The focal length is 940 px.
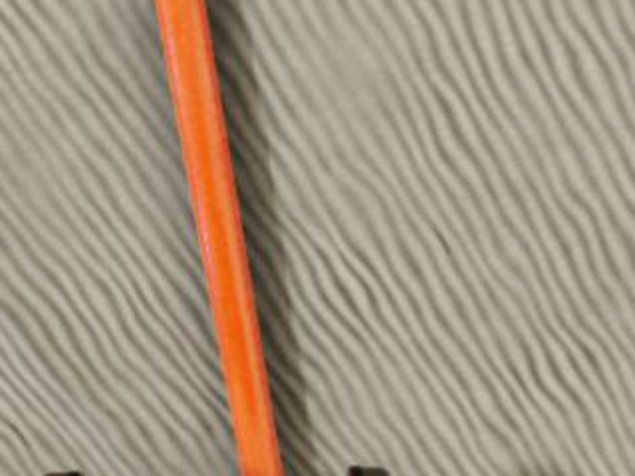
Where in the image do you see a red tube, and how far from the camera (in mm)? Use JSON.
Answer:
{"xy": [191, 62], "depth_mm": 146}

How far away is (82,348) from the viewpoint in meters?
0.168

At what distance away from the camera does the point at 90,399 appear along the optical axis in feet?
0.558

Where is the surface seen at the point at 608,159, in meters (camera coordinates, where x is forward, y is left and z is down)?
(0.163, -0.049, -0.013)

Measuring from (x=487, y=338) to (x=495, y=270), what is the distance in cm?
1.3

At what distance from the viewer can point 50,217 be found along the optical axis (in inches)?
6.36

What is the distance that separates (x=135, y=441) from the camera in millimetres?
174

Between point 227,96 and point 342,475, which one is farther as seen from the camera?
point 342,475

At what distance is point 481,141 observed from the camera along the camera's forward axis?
161 mm

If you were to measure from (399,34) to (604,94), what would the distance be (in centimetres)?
3.6

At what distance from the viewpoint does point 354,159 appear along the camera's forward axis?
0.530ft

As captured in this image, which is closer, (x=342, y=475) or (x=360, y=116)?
(x=360, y=116)

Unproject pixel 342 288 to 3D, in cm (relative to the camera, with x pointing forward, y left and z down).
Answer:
(16.9, -0.4, 0.9)

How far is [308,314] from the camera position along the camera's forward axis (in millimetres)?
170

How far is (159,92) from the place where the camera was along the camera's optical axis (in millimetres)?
156

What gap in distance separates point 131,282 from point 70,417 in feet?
0.097

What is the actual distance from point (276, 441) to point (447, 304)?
0.040 m
